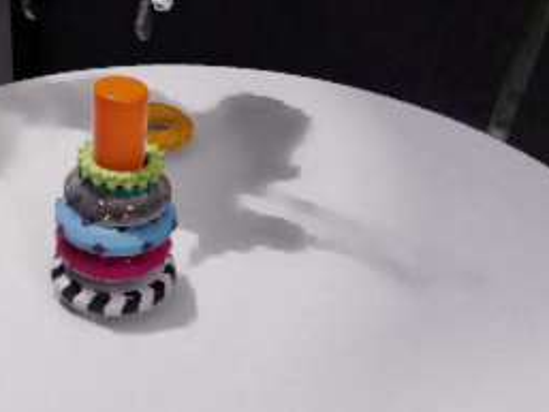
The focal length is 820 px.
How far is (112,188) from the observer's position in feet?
2.099

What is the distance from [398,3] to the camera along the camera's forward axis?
1.716 m

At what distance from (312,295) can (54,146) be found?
337mm

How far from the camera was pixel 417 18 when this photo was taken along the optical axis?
1.698 m

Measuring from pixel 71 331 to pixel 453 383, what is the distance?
0.323 m

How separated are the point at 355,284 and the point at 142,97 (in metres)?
0.283

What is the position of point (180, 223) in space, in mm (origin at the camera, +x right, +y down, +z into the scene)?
(-91, 18, 823)

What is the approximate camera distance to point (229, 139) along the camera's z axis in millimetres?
969

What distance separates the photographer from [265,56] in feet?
6.605

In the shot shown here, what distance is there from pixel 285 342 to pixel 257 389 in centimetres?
6.1

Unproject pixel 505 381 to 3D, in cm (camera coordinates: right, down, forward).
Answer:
(20.4, 15.4, 70.0)

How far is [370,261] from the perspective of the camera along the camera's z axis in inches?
32.10

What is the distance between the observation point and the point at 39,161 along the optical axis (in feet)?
2.873

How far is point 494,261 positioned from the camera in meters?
0.846
